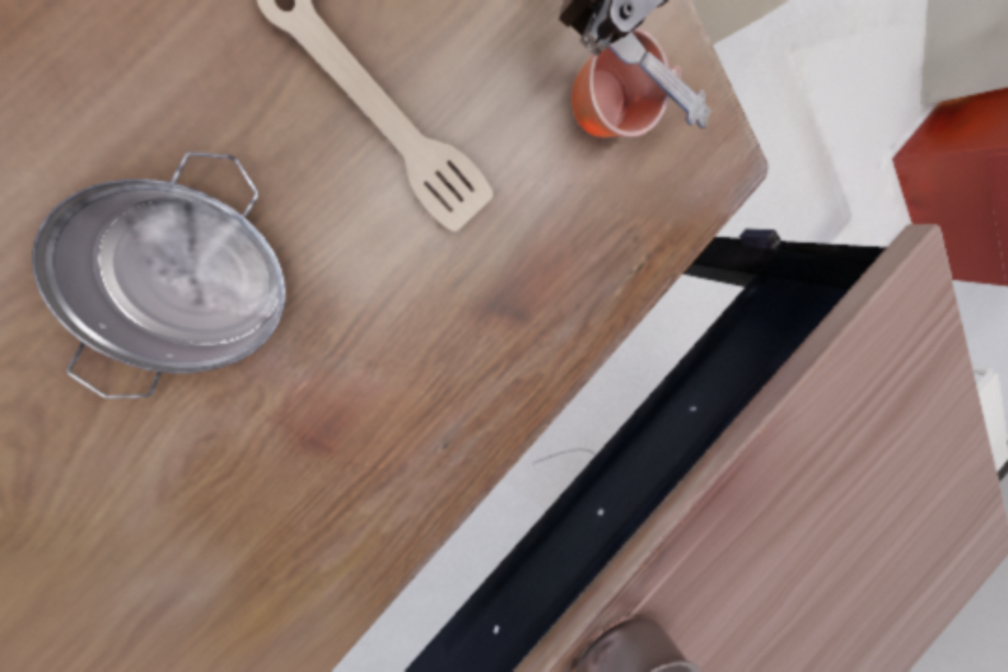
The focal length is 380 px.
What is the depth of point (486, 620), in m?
0.47
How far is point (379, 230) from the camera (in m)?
0.25
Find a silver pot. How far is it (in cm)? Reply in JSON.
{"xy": [204, 303], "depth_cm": 22.5}
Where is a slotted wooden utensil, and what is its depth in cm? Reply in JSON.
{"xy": [424, 152], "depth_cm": 23.5}
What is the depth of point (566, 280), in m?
0.30
